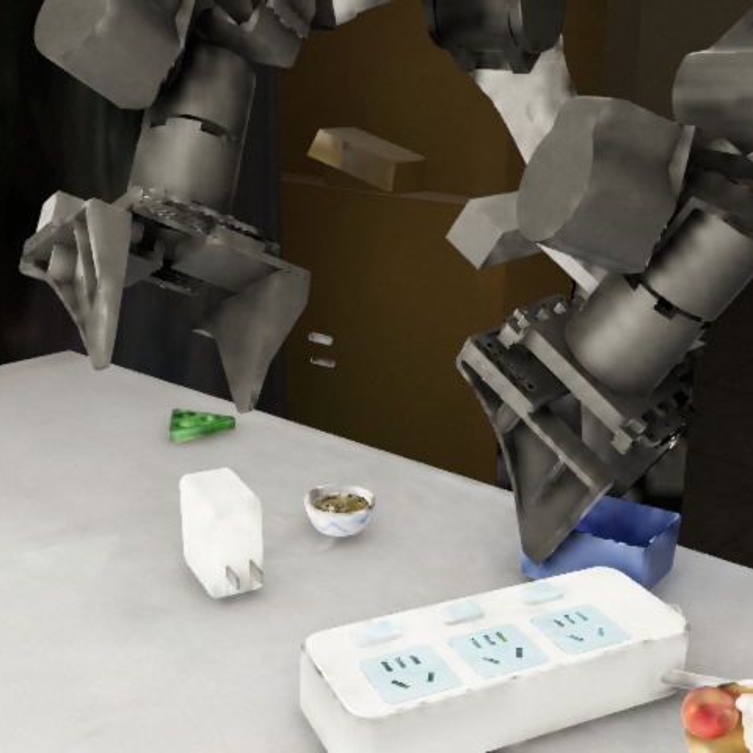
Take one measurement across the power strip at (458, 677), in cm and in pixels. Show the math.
True span ≈ 17.4 cm
Endpoints: (304, 714), (689, 624)
Span in the image = √((689 - 304)² + (714 - 624)²) = 395 px
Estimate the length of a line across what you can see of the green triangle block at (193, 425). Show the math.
True span ≈ 4.8 cm
Endpoints: (169, 425), (235, 425)
Span in the image = 235 - 169 = 66 px
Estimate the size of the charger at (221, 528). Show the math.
True span ≈ 7.0 cm
Endpoints: (218, 469), (226, 595)
Span in the image = √((226 - 218)² + (595 - 469)²) = 126 px
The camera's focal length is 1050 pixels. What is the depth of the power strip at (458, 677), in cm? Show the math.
Distance = focal length × true span / span in the image = 1050 × 17.4 / 395 = 46.3 cm
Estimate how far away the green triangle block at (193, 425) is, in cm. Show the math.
Distance = focal length × true span / span in the image = 1050 × 4.8 / 66 = 76.4 cm
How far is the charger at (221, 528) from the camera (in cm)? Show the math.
Distance = focal length × true span / span in the image = 1050 × 7.0 / 126 = 58.3 cm
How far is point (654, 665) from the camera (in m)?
0.46
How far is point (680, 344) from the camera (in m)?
0.52
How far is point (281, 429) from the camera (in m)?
0.80
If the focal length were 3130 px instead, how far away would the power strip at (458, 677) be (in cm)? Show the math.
Distance = focal length × true span / span in the image = 3130 × 17.4 / 395 = 137.9 cm
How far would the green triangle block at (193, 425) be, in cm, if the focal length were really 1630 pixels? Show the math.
Distance = focal length × true span / span in the image = 1630 × 4.8 / 66 = 118.5 cm
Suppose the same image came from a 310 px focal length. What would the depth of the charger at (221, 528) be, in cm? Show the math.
Distance = focal length × true span / span in the image = 310 × 7.0 / 126 = 17.2 cm
